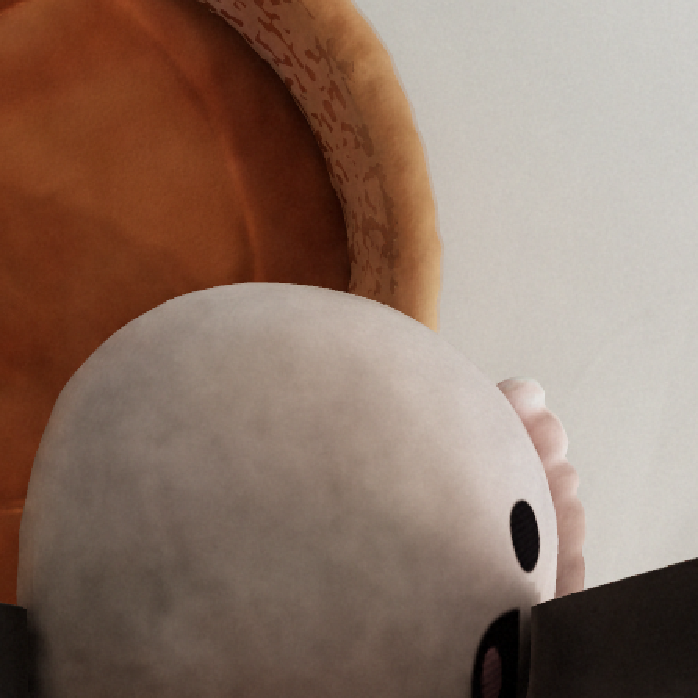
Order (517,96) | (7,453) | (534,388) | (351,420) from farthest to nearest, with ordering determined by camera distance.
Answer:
1. (517,96)
2. (7,453)
3. (534,388)
4. (351,420)

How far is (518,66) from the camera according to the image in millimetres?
247

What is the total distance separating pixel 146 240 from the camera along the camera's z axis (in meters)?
0.22

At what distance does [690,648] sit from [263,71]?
0.670ft

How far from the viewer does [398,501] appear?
80 mm

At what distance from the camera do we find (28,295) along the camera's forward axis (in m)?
0.21

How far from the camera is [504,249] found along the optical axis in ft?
0.80

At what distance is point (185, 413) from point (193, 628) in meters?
0.02

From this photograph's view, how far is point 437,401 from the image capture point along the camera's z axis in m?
0.09

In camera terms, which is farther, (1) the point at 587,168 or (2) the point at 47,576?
(1) the point at 587,168

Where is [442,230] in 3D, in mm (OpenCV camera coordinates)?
(31, -39, 240)

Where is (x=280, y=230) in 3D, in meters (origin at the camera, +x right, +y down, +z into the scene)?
(-0.021, -0.036, 0.223)

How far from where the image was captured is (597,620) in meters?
0.07

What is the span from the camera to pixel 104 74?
8.60 inches

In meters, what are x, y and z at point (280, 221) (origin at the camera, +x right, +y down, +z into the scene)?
(-0.021, -0.039, 0.223)

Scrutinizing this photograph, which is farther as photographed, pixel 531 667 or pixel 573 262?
pixel 573 262

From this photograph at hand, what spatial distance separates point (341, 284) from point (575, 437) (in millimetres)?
96

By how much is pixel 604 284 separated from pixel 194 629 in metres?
0.21

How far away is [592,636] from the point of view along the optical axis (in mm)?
70

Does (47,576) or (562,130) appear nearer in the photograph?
(47,576)

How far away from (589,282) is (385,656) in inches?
7.73

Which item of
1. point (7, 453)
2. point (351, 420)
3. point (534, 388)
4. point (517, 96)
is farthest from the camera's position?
point (517, 96)

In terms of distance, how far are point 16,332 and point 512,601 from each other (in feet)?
0.57
